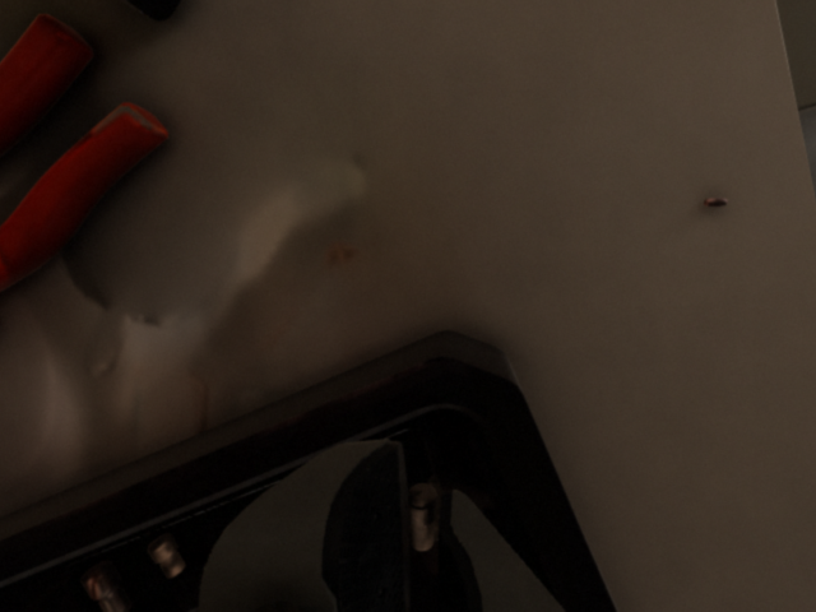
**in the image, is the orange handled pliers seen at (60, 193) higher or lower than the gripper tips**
higher

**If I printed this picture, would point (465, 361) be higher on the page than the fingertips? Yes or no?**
yes

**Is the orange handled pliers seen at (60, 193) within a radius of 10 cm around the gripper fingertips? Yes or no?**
no

